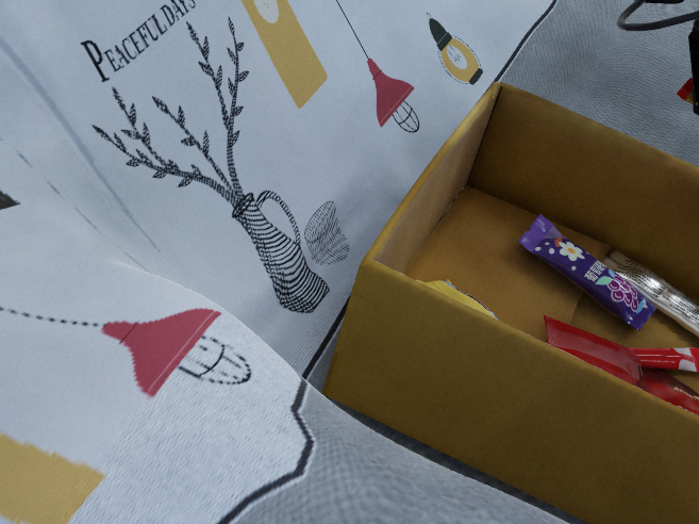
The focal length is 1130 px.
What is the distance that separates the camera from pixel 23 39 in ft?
2.165

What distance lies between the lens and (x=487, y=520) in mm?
511

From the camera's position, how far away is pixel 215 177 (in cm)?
78.4

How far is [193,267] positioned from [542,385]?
0.761ft

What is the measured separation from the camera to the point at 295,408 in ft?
1.749

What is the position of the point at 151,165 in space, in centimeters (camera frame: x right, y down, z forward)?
(-12.7, -6.2, 73.3)

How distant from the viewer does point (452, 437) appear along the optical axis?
0.725m

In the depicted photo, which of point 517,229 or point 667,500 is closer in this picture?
point 667,500

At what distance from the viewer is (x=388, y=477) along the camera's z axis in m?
0.518

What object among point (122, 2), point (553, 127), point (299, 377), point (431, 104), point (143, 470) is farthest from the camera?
point (431, 104)

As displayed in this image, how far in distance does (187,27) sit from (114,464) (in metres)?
0.385

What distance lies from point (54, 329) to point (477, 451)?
305 millimetres

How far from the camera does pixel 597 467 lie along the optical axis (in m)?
0.690

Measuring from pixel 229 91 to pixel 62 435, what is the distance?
374 millimetres

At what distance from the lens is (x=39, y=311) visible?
53.9cm

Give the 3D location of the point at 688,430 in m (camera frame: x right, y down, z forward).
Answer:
(0.194, 0.097, 0.645)

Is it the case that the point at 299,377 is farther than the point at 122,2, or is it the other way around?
the point at 122,2
